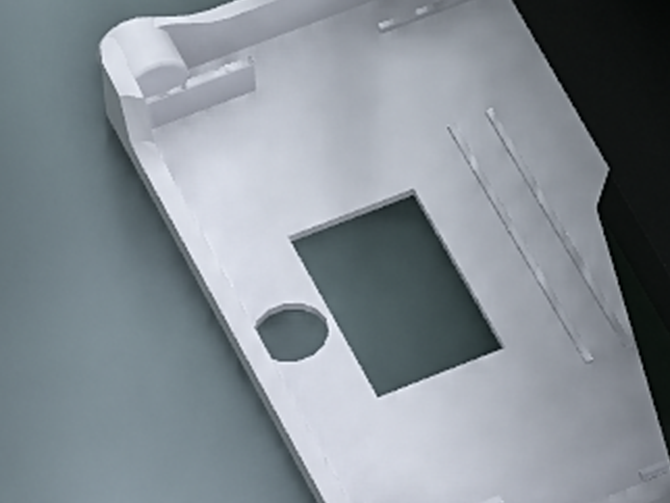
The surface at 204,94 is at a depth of 52.9 centimetres.
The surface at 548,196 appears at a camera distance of 52.5 centimetres.
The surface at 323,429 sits 51.0 centimetres from the camera.
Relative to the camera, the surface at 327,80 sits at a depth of 53.3 centimetres.
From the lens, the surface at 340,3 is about 53.6 centimetres away.
